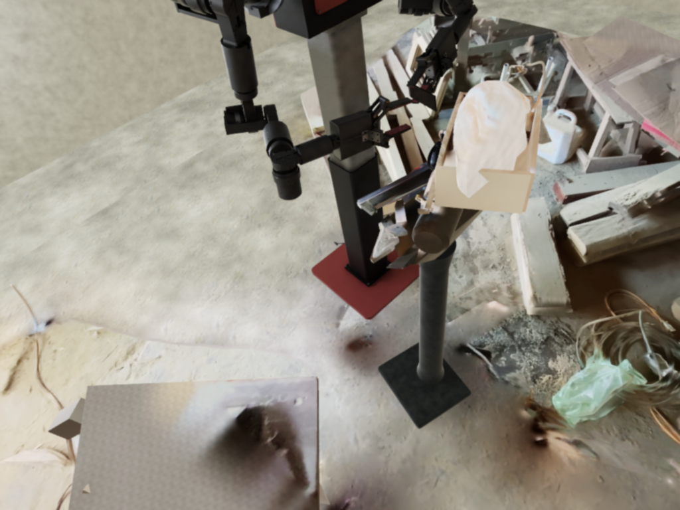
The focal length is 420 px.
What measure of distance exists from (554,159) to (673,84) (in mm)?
684

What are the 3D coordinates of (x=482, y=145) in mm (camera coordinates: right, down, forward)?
(274, -211, 816)

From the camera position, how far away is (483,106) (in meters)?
0.847

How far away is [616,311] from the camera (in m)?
1.968

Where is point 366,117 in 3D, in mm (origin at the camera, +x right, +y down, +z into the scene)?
(63, -331, 1020)

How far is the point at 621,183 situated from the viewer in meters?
2.383

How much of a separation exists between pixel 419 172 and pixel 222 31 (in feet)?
1.984

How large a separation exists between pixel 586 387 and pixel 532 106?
4.234ft

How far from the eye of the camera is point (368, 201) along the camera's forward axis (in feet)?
3.622

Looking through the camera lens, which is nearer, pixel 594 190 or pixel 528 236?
pixel 528 236

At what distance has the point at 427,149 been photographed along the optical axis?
2898 millimetres

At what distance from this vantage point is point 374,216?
194.9 cm

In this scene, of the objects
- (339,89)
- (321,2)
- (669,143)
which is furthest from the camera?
(669,143)

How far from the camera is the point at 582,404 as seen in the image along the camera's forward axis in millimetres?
1688

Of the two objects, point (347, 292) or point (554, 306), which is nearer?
point (554, 306)

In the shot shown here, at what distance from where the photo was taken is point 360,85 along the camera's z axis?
148.3 cm

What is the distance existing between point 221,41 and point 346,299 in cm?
142.4
